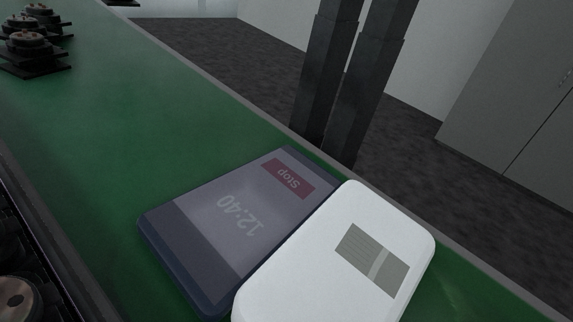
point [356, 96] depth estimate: 52 cm
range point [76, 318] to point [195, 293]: 5 cm
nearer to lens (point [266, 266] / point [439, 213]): Point [266, 266]
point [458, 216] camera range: 151 cm
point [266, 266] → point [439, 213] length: 155 cm
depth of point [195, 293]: 17 cm
